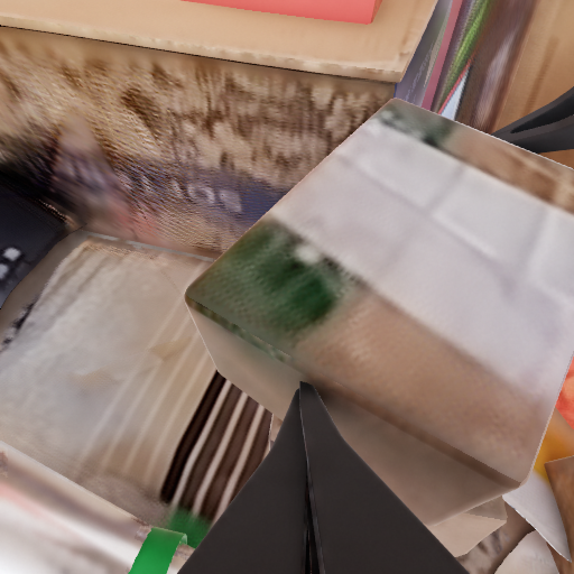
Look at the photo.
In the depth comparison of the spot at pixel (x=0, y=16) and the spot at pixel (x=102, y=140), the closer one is the spot at pixel (x=0, y=16).
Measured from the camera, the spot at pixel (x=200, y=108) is twenty-six centimetres away.
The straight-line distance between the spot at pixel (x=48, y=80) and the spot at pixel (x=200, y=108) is twelve centimetres.
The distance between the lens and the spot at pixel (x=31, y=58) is twenty-seven centimetres.
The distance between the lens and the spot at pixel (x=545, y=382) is ten centimetres.
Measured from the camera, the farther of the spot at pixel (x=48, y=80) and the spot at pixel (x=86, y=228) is the spot at pixel (x=86, y=228).
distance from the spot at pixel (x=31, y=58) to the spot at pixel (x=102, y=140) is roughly seven centimetres
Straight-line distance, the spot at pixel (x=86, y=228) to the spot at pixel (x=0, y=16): twenty-five centimetres.
